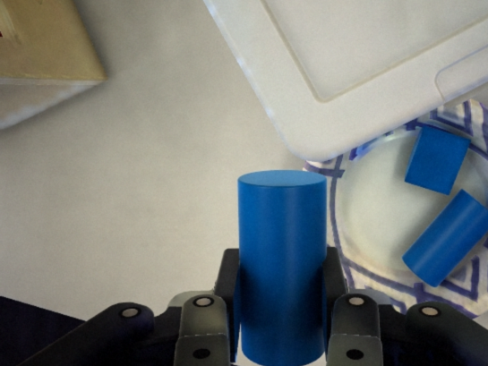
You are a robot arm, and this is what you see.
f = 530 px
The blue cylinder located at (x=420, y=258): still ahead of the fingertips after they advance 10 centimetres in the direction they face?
yes

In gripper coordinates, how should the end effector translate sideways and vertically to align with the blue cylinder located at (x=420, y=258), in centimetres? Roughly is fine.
right by 9 centimetres, down by 6 centimetres

